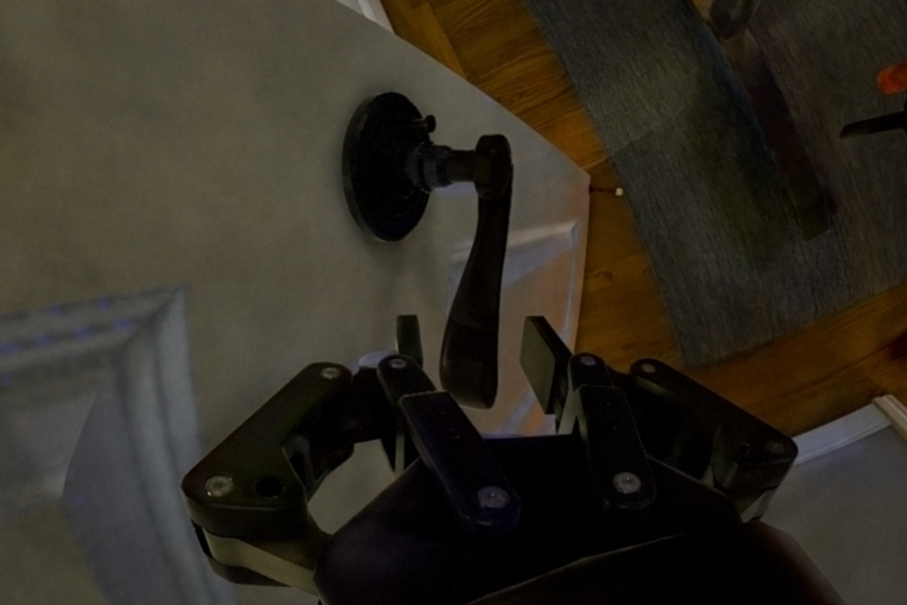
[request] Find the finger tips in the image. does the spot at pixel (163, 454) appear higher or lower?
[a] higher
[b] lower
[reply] b
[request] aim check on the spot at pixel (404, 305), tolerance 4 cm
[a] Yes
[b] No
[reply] a
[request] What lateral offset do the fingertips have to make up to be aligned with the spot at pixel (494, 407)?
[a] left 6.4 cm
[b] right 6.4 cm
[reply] b
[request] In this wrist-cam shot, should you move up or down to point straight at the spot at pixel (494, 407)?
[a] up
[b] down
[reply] b
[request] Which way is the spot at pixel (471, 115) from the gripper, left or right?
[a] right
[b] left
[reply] a
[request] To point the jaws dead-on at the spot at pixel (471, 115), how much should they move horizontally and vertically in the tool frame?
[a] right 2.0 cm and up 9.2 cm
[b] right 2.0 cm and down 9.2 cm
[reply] a
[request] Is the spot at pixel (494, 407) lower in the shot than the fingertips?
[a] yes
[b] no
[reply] a
